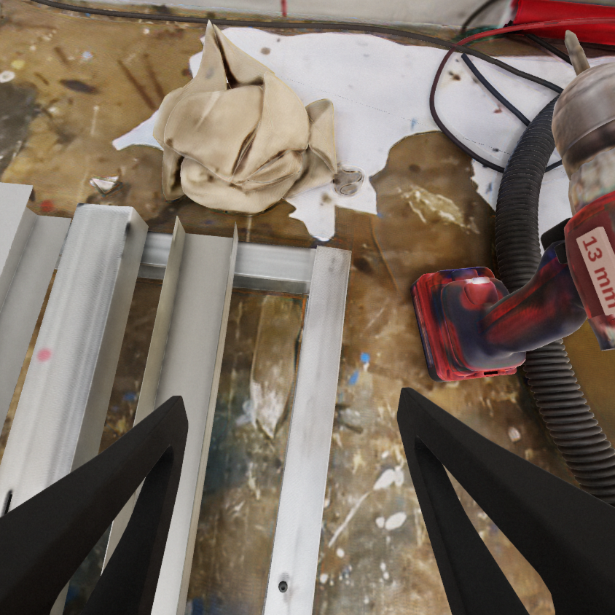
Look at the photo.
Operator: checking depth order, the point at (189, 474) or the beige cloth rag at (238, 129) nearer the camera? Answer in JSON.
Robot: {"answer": "point at (189, 474)"}
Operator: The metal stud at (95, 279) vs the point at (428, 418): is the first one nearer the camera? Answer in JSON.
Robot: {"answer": false}
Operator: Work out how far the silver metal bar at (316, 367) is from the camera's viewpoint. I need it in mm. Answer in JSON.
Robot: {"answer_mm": 300}
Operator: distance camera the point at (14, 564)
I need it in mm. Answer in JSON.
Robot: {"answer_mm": 44}
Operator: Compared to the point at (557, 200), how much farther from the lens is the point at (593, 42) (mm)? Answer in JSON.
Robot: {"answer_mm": 73}
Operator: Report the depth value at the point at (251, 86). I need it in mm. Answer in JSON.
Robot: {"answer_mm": 310}
